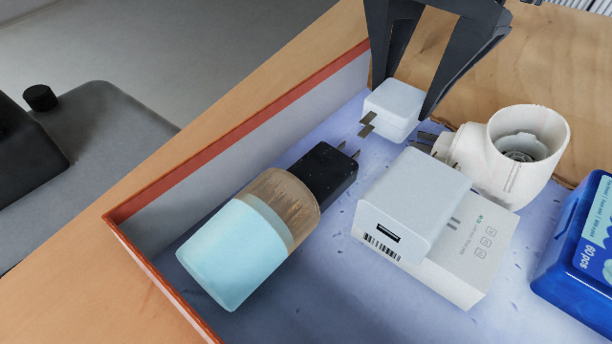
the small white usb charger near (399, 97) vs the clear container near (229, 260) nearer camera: the clear container
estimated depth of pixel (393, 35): 25.9cm
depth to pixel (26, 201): 43.9cm
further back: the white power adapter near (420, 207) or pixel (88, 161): pixel (88, 161)
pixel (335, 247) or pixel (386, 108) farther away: pixel (386, 108)
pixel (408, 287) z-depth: 18.5cm
